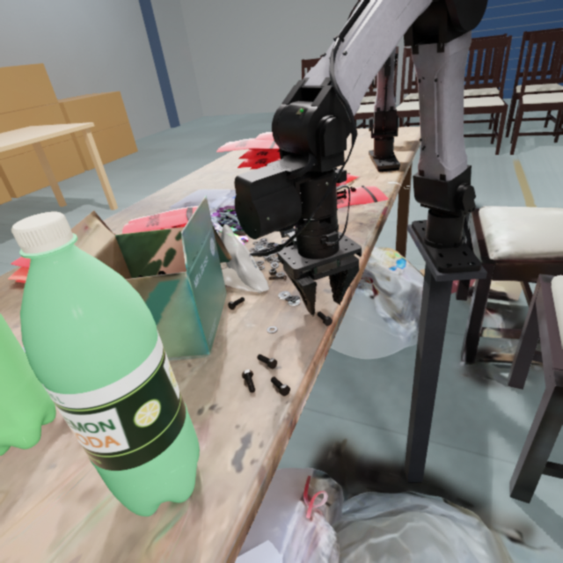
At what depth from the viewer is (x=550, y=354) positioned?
0.881m

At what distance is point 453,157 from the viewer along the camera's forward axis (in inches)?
22.90

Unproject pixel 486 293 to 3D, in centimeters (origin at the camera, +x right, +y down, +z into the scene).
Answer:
(69.8, 4.0, 128.6)

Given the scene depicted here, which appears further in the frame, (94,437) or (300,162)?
(300,162)

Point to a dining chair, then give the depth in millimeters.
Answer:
(532,457), 928 millimeters

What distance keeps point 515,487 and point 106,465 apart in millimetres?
1113

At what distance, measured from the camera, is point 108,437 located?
28.1cm

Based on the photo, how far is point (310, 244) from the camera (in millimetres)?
488

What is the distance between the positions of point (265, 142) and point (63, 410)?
954 mm

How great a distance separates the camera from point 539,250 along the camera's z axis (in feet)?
3.964

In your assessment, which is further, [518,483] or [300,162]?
[518,483]

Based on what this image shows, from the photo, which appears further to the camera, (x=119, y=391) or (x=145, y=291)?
(x=145, y=291)

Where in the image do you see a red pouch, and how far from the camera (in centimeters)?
(360, 197), 97.6 centimeters

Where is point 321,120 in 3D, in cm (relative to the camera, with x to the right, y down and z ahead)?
(4.2, -17.1, 40.1)

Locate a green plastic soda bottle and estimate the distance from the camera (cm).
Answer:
[69, 354], 24.2 cm

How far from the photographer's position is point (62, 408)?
0.888 feet

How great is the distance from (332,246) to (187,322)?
0.715 ft

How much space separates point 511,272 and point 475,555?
0.821 m

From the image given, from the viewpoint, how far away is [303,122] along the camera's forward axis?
1.317ft

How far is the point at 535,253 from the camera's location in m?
1.208
